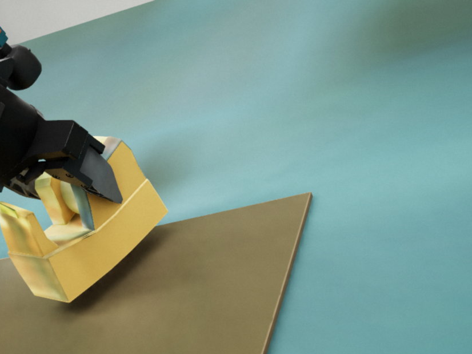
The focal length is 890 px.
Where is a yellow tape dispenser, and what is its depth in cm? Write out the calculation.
Pixel: (43, 260)
Edges: (14, 265), (144, 175)
Apparent size = √((144 - 14)² + (265 - 175)²) = 158 px
Real size ≈ 13.2 cm
Depth = focal length · real size / apparent size = 890 · 13.2 / 158 = 74.4 cm
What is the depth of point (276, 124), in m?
0.936
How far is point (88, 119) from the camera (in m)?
1.186
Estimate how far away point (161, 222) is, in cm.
83.1
